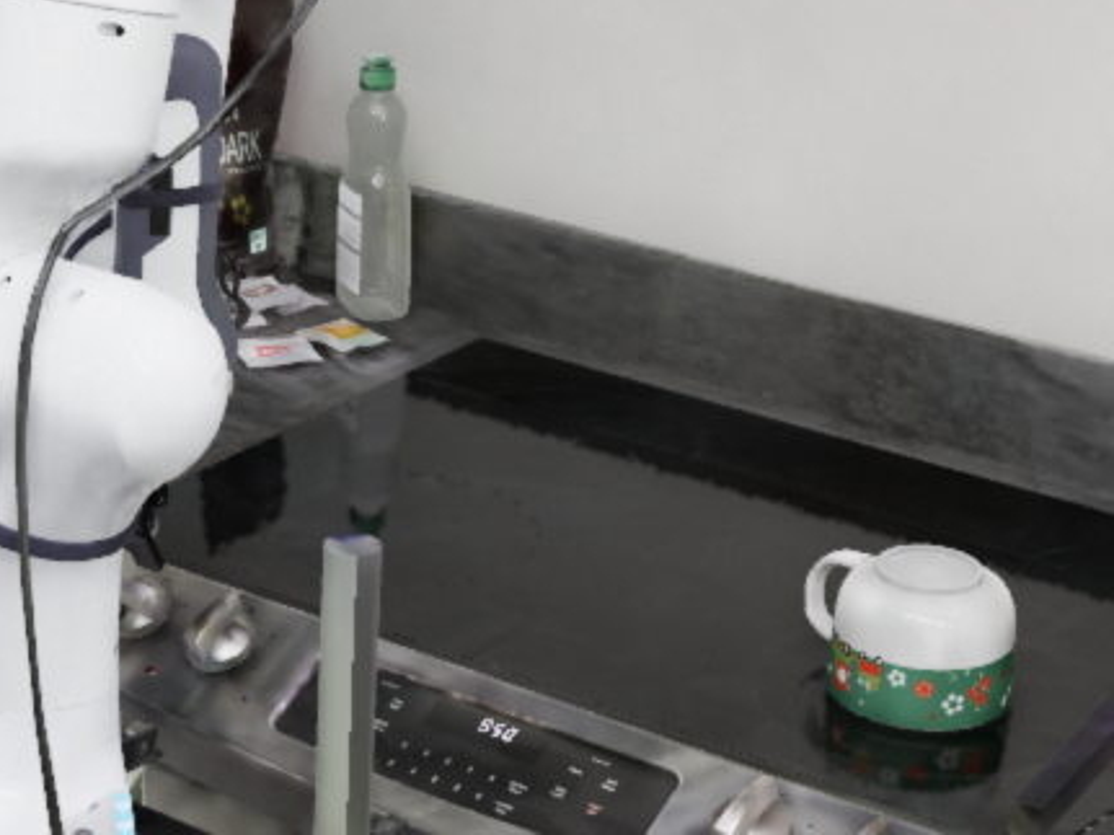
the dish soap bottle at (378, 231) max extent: 0.2 m
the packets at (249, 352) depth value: 2.8 m
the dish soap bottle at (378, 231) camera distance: 2.9 m
